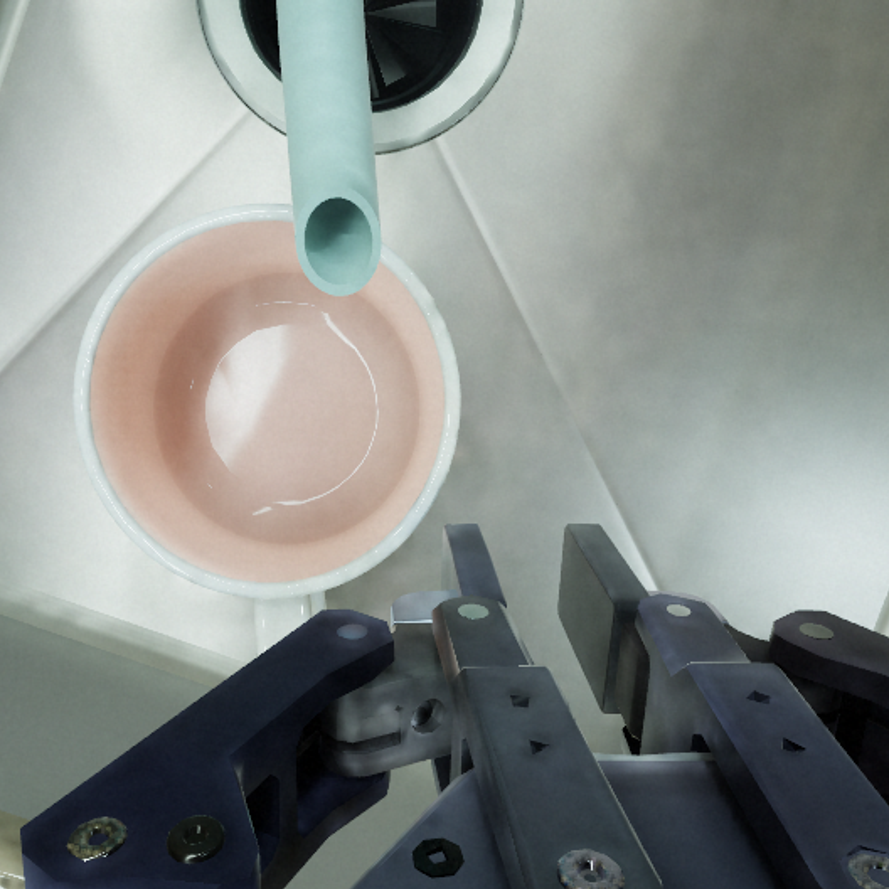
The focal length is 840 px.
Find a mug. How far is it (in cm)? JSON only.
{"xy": [258, 425], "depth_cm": 30.4}
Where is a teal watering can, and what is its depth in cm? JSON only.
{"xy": [335, 125], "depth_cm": 13.4}
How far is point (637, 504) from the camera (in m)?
0.315
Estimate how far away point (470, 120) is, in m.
0.309
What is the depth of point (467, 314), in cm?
31.2
